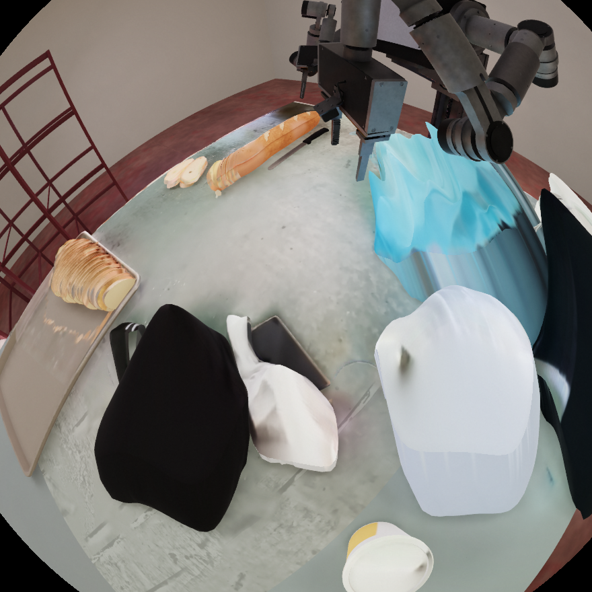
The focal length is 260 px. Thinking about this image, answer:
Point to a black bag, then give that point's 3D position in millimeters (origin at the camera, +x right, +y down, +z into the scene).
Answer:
(158,422), at (-185, 171, 294)

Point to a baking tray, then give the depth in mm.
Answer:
(38, 362), 459 mm

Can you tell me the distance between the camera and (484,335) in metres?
0.275

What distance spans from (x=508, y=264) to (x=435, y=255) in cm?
12.6

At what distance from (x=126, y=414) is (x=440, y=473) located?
42.8 cm

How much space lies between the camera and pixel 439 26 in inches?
5.38

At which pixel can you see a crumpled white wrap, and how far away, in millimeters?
(297, 430), 329 millimeters

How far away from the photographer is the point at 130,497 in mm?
290

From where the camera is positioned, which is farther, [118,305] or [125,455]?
[118,305]

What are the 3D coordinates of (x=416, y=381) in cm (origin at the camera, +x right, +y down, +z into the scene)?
(14.3, 10.3, 28.2)

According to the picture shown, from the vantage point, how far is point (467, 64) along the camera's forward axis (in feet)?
0.520

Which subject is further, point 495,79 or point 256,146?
point 256,146

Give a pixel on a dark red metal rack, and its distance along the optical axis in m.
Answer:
(32, 195), 0.866 m

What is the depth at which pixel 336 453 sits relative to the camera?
1.060 feet

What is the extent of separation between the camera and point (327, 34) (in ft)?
1.597

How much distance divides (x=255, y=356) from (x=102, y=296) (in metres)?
0.364

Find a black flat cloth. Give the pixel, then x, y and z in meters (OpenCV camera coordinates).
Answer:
[574, 369], at (0.430, 0.123, 0.232)

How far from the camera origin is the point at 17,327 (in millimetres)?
503

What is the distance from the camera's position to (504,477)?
0.700 ft

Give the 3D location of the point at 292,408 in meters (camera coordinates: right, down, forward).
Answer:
(-0.005, 0.153, 0.338)

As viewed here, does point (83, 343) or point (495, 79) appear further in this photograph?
point (83, 343)

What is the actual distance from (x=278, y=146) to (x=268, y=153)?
0.155 feet
